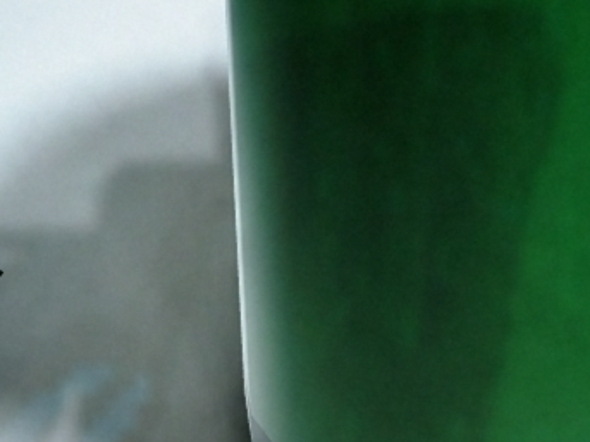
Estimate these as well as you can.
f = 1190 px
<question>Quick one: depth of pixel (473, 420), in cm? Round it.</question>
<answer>approximately 13 cm</answer>
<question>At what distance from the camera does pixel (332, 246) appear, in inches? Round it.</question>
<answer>approximately 5 in</answer>
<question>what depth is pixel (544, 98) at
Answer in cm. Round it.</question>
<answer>approximately 10 cm</answer>
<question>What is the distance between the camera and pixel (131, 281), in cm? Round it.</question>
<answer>approximately 19 cm</answer>
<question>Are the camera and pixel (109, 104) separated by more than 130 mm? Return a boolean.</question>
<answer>true</answer>
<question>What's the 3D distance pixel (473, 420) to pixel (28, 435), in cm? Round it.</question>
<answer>approximately 7 cm</answer>
